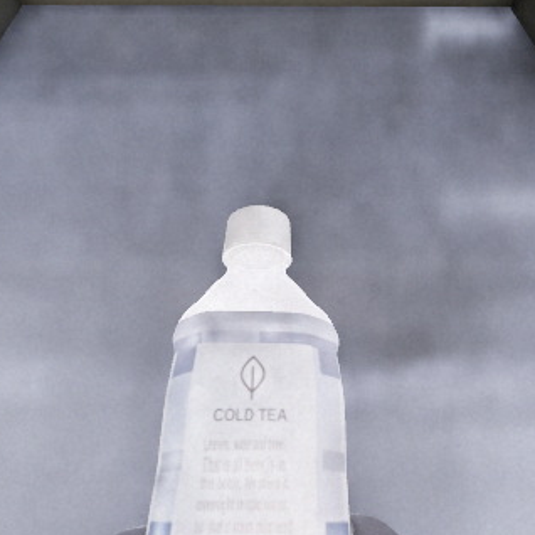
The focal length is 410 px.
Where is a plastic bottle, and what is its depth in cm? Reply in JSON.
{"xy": [271, 402], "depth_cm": 12.9}
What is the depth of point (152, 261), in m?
0.25
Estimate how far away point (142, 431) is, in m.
0.20
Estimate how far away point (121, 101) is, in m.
0.33
